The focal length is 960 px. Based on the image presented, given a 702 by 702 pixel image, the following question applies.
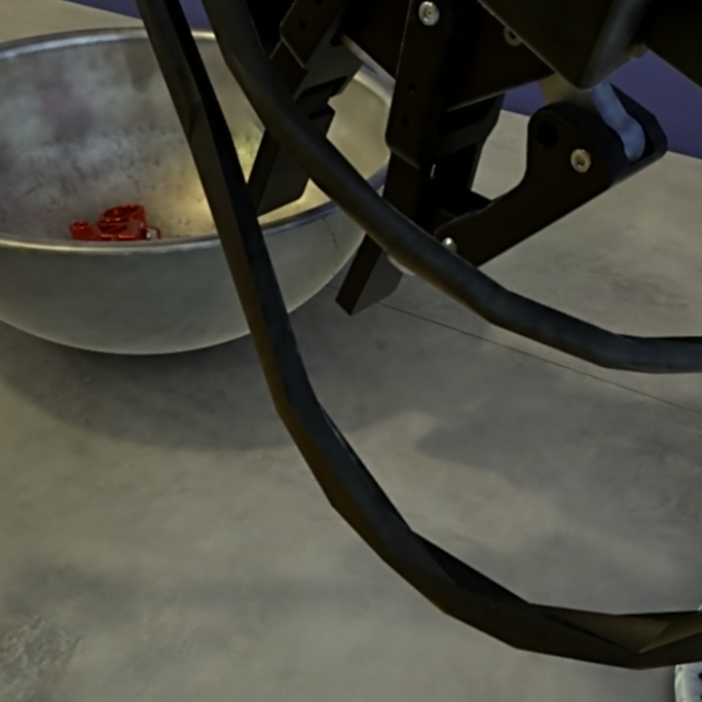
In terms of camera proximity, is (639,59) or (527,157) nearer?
(527,157)

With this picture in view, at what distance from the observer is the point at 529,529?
0.970ft

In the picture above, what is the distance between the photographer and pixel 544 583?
27.9cm

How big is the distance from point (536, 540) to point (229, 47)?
22.0 centimetres

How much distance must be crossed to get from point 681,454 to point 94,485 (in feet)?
0.641

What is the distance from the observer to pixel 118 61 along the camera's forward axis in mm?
432

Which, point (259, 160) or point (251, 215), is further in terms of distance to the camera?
point (259, 160)

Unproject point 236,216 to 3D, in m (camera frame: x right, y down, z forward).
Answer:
(-0.013, -0.015, 0.108)

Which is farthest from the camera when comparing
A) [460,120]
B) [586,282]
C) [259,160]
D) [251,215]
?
[586,282]

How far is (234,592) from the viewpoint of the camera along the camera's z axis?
0.274m

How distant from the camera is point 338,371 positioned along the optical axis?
1.175 feet

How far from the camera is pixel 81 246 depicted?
0.905 ft

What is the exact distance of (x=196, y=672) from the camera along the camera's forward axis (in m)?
0.253

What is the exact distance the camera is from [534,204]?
219mm

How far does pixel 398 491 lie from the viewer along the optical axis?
30.8 centimetres

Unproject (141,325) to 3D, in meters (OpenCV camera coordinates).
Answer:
(-0.067, -0.008, 0.309)

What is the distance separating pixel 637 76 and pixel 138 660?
42.3 cm

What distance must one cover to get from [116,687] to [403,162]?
0.152 metres

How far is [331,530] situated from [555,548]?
6.8 centimetres

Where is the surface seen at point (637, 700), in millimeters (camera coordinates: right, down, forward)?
(75, 91, 248)

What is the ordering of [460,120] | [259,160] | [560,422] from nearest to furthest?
[460,120], [259,160], [560,422]

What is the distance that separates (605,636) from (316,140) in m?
0.060
